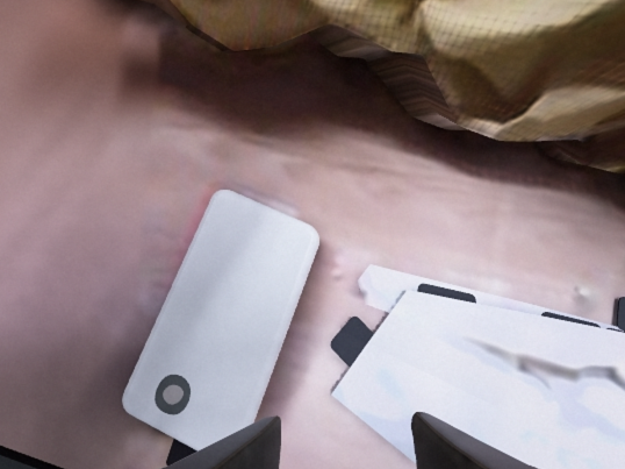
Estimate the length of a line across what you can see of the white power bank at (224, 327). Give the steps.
True size ≈ 15.9 cm
Endpoints: (169, 449), (277, 210)
Size in pixels = √((277 - 169)² + (449 - 210)²) = 262 px
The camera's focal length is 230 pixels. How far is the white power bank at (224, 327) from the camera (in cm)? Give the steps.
Depth = focal length × true size / size in pixels = 230 × 15.9 / 262 = 14.0 cm
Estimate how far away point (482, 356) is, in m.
0.145
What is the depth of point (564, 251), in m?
0.160
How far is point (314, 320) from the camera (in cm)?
15.7
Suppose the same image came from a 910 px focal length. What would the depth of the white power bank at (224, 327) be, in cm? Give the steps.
Depth = focal length × true size / size in pixels = 910 × 15.9 / 262 = 55.2 cm
